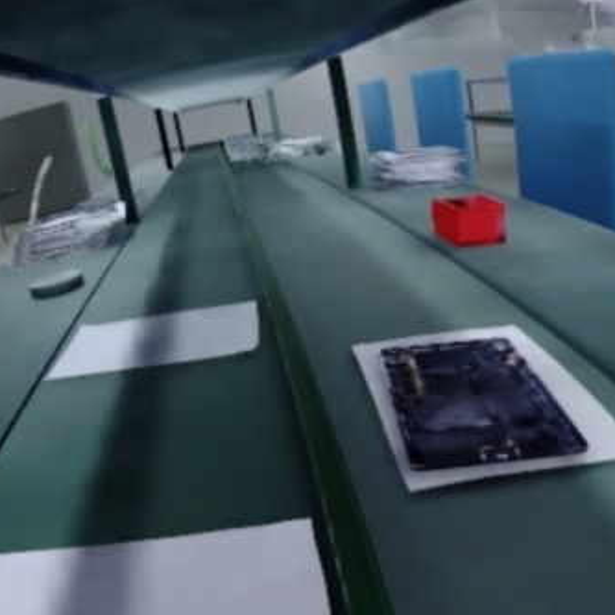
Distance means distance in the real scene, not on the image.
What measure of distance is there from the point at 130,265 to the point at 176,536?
0.955 metres

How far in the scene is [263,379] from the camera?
0.658 metres

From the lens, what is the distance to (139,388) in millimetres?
666

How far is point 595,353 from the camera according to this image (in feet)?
2.065

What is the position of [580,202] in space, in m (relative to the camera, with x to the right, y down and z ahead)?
(0.733, -0.290, 1.505)

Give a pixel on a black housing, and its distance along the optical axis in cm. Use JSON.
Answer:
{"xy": [495, 420], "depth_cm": 52.3}

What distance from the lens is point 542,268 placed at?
3.063 ft

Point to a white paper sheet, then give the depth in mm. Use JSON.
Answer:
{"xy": [241, 604], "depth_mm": 342}

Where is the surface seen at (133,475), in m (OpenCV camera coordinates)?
(-0.149, 0.146, 0.495)

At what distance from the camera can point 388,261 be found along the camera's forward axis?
3.486ft

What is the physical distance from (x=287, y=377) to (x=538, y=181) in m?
1.359

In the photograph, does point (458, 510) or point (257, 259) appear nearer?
point (458, 510)

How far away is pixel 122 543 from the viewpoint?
40.3 cm

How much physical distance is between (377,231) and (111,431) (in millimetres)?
848

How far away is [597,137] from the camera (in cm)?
136.2

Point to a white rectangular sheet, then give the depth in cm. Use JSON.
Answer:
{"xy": [597, 423], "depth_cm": 50.2}

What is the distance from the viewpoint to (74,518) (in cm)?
43.9

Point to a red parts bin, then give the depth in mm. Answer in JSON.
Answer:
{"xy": [484, 217], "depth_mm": 1073}

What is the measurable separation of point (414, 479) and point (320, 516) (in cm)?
8.2

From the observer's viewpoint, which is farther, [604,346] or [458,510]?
[604,346]
